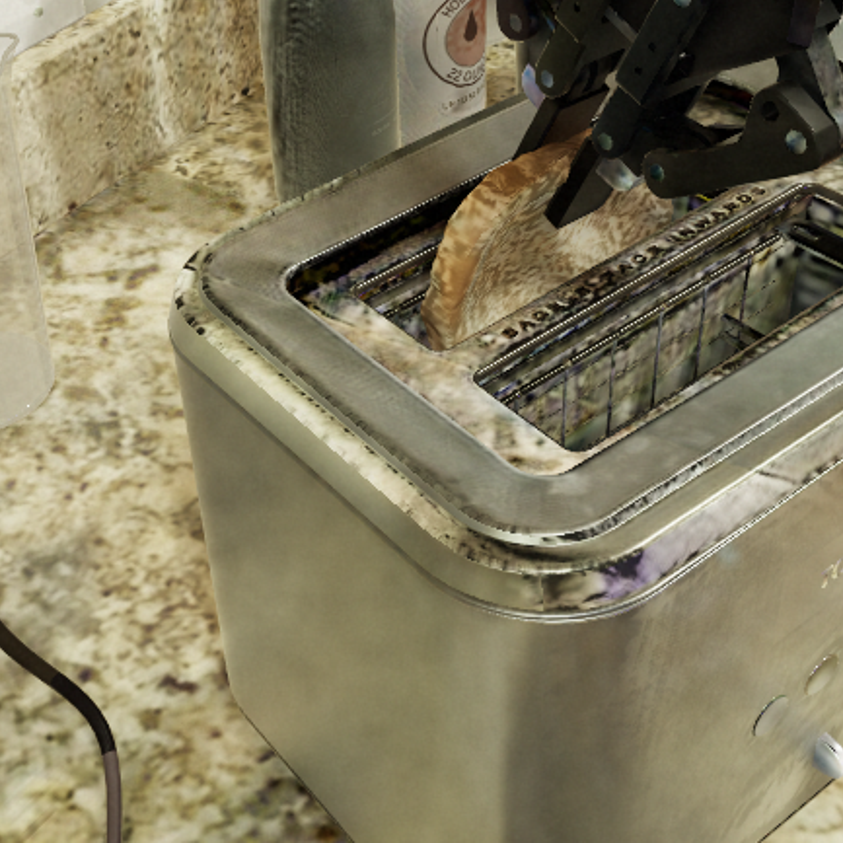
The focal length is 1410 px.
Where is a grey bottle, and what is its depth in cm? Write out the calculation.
Pixel: (349, 113)
Edge pixels: (259, 19), (395, 8)
Apparent span = sqrt((395 - 259)^2 + (19 - 8)^2) = 136 px
Real span: about 7.1 cm
Distance = focal length * real span / apparent span = 1410 * 7.1 / 136 = 73.6 cm
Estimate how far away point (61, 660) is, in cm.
57.0
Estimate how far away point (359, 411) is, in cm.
37.3
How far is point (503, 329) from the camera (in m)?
0.41
